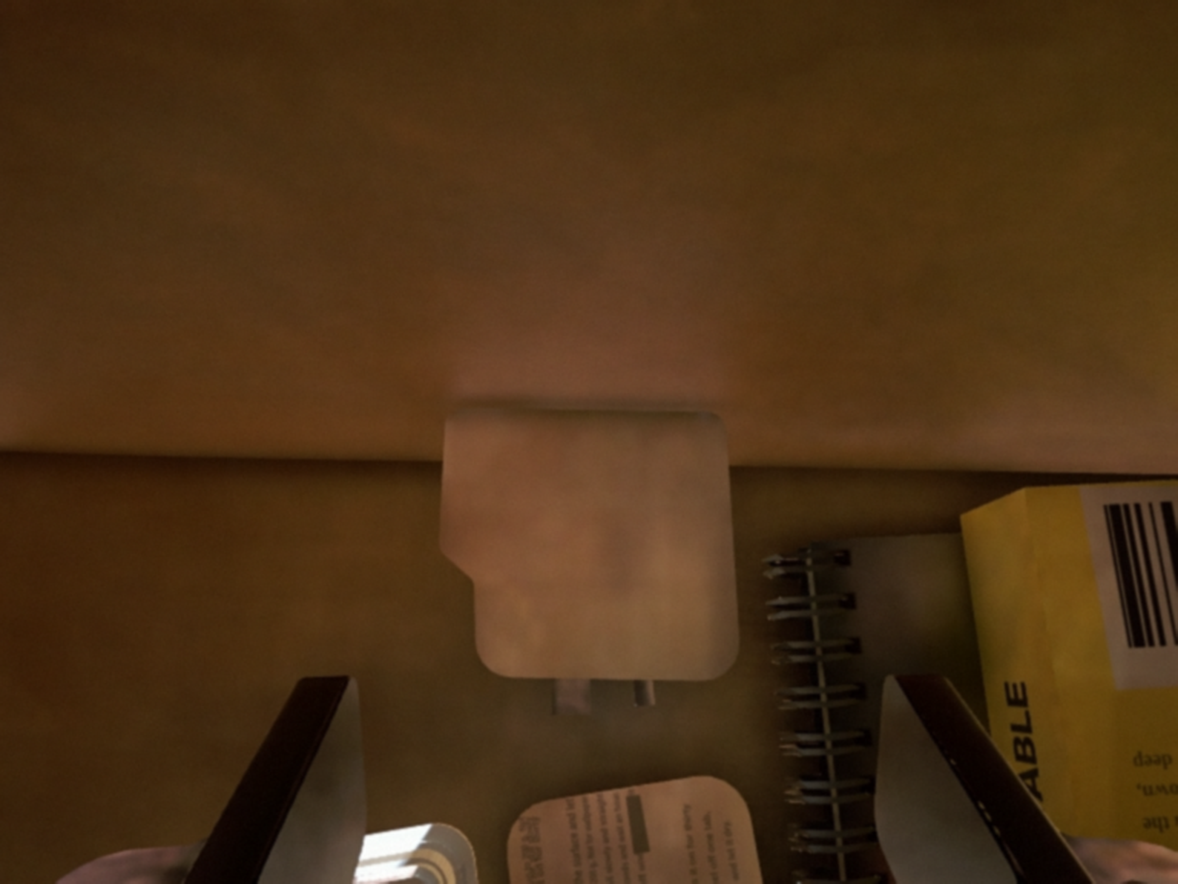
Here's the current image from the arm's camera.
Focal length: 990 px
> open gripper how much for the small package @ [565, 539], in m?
It measures about 0.05 metres.
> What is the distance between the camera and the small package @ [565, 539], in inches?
6 inches from the camera.
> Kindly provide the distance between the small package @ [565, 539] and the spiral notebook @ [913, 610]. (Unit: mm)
I'd say 75 millimetres.
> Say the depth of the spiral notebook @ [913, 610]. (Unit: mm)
The depth is 191 millimetres.
